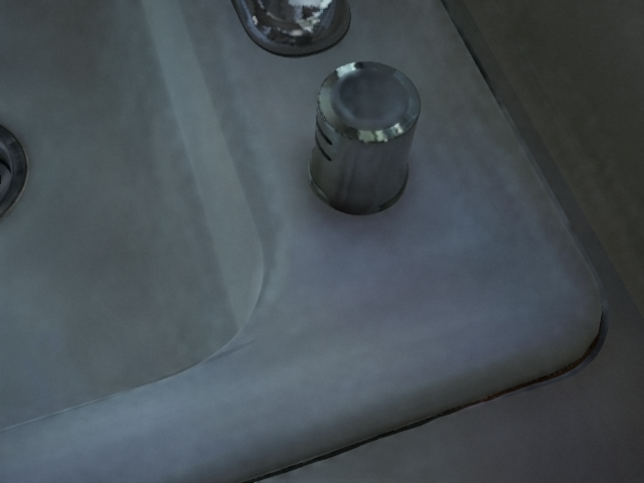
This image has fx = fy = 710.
[request] Depth estimate for the chrome air gap cap @ [379, 101], please. I need it in cm. Leave out the unit.
[reply] 28.0
[request] Which one is less deep in the scene, the spot at pixel [270, 44] or the spot at pixel [525, 284]?
[reply] spot at pixel [525, 284]
[request] Which is at a greater distance from the camera, the spot at pixel [195, 222] or the spot at pixel [632, 314]?
[reply] spot at pixel [195, 222]
[request] From the camera, how far is the spot at pixel [623, 376], in cm? Leave out the unit.
[reply] 30.0
[request] what's the real distance the spot at pixel [438, 13] to the chrome air gap cap @ [379, 101]
I need it in cm. Leave out the unit.
[reply] 12.0
[request] checking depth order, the spot at pixel [133, 344] or the spot at pixel [438, 13] nearer the camera?
[reply] spot at pixel [438, 13]
[request] Measure the straight-line distance from the spot at pixel [133, 344] to the spot at pixel [270, 44]. I need it in cm. Leave out the unit.
[reply] 23.7
